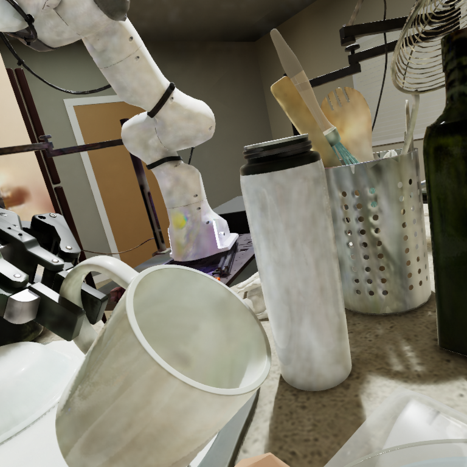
<question>How much jaw opening does the white bottle located at 273,179 require? [inches]</question>
<answer>roughly 2.7 inches</answer>
<question>Quick check: how far is the white bottle located at 273,179 from the wire skimmer located at 413,11? [inches]</question>
<answer>roughly 5.8 inches</answer>
<question>How long do you think the white bottle located at 273,179 is? [inches]</question>
<answer>roughly 8.6 inches</answer>
<question>What is the Euclidean distance between the kitchen utensil located at 298,81 and the white cup located at 199,376? [inches]</question>
<answer>roughly 12.4 inches</answer>
<question>Of the two, the kitchen utensil located at 298,81 and the wire skimmer located at 413,11, which one is farther back?</question>
<answer>the kitchen utensil</answer>
